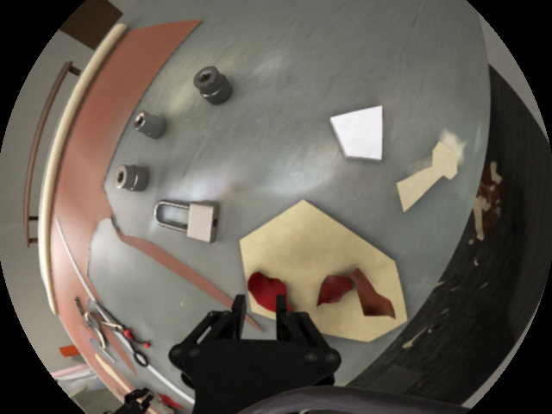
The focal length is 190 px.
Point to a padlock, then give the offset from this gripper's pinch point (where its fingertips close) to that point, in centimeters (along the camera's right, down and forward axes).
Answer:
[201, 212], offset (-7.6, -7.1, 7.3)

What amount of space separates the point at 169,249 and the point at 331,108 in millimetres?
289

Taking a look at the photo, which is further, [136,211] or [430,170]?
[136,211]

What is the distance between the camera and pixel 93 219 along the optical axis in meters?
0.294

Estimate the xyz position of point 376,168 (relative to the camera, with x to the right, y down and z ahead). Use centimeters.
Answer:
(11.4, -4.3, 19.6)

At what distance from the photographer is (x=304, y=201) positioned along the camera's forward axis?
0.673ft

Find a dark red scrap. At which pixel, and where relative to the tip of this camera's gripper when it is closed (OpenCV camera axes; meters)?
[334,295], offset (0.077, 0.022, 0.051)

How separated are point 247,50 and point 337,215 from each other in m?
0.275

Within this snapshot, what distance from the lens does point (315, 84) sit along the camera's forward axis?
0.688 ft

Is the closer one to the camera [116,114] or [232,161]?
[232,161]

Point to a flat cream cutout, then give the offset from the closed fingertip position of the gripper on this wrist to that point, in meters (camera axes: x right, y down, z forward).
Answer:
[417,185], offset (0.178, -0.103, 0.041)

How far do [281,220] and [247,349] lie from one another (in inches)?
5.63

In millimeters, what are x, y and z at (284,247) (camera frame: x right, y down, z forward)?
(9, 44, 209)

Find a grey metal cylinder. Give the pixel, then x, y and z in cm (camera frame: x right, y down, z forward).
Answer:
(128, 177), at (-20.9, -4.2, 21.6)

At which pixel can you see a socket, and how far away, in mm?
(221,88), 206 mm

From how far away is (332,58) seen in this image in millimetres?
205

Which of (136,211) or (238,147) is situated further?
(136,211)

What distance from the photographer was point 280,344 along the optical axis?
0.281 feet

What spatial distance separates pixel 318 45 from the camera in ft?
0.684

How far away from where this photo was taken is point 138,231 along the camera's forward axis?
10.27 inches

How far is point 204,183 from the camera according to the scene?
236mm

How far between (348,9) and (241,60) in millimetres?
223

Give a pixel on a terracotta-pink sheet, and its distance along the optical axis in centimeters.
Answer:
(122,74), 29.6 centimeters
